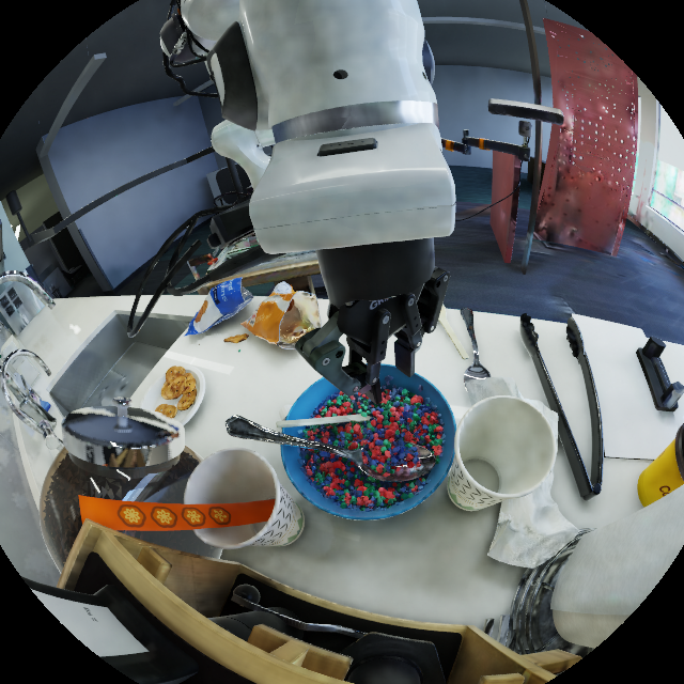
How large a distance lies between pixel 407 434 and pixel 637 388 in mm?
410

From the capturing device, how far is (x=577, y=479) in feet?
0.665

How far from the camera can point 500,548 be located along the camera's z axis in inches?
7.02

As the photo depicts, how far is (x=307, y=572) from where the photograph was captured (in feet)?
0.686

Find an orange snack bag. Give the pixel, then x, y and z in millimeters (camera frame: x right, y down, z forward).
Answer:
(291, 312), at (-99, -57, 526)

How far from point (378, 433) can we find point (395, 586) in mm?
166

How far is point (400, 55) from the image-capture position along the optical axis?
6.5cm

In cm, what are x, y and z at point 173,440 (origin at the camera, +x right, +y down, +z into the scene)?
(-14.0, 8.2, 18.9)

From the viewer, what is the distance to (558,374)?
320 mm

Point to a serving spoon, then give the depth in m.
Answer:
[245,430], 0.260 m

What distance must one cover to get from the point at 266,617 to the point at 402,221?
0.893 ft

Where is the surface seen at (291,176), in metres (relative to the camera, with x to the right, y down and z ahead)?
(-0.016, -0.051, 0.074)

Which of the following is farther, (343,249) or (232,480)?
(232,480)

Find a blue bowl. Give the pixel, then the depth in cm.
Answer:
(298, 483), 23.1 cm

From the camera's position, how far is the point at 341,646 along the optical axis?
139 mm

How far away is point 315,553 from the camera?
225mm

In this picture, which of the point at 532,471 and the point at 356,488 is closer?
the point at 532,471

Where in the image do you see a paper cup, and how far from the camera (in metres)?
(516,459), 0.210 metres

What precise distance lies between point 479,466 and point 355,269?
0.255 m

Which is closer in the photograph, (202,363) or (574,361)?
(574,361)

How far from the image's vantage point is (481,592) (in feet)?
0.527

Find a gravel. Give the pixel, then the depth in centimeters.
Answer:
(395, 430), 27.2 centimeters
